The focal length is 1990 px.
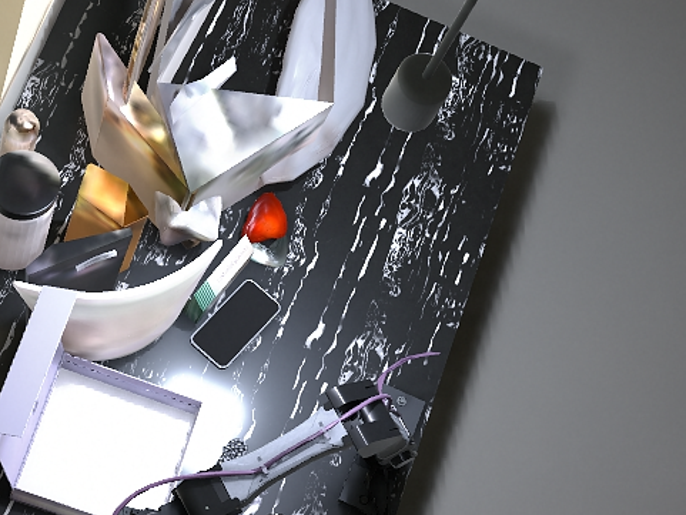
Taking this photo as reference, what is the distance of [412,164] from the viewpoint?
3.34 metres

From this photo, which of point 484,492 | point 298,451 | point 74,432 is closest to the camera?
point 298,451

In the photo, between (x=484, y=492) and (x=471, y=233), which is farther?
(x=484, y=492)

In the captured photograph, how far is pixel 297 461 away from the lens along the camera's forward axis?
2.67m

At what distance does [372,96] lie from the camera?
3.37m

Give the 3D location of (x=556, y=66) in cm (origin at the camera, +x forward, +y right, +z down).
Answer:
(401.9, 43.3, -38.7)

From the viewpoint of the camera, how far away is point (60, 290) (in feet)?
9.17

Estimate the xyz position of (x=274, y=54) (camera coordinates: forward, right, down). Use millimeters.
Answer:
(3356, -115, -341)

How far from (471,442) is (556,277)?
39.1cm

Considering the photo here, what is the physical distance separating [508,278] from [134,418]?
101.0 cm

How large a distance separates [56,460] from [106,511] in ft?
0.35

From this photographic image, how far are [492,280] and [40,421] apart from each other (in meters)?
1.12

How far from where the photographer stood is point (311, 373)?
315.6 centimetres

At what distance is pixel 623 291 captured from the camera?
3.86 m

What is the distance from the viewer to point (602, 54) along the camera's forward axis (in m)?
4.05

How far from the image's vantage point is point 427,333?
10.595ft

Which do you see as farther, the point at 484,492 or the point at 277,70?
the point at 484,492
